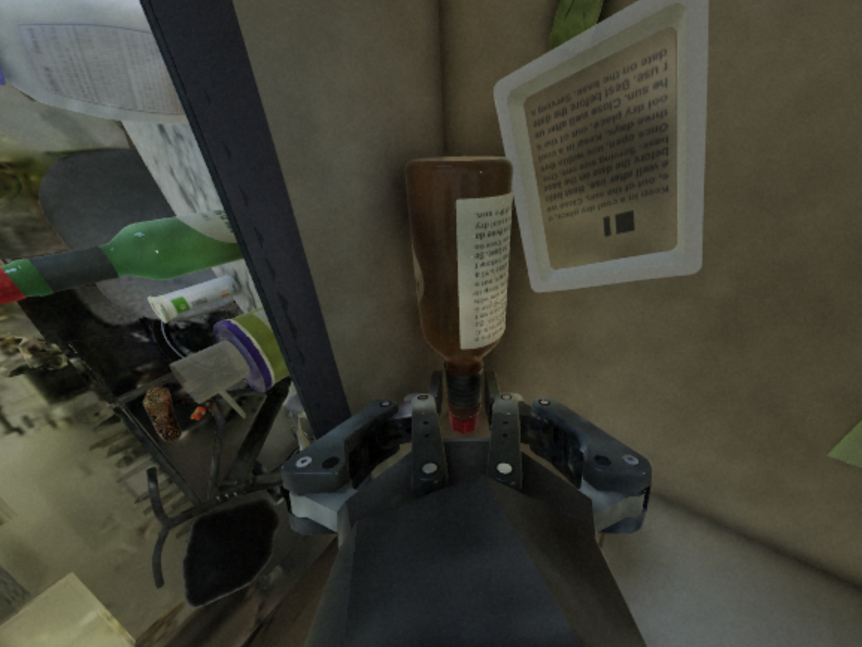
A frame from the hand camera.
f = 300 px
Q1. Wider than 3 cm? I mean the brown sauce bottle seen at (470, 281).
A1. yes

Q2. In this picture, how far from the camera is the plastic tray?
A2. 12.9 cm

Q3. Which object has the greater depth, the green bottle seen at (145, 252) or the brown sauce bottle seen at (470, 281)?
A3. the green bottle

Q4. How far is the green bottle seen at (145, 252) away from the brown sauce bottle seen at (470, 281)?
A4. 27.1 cm

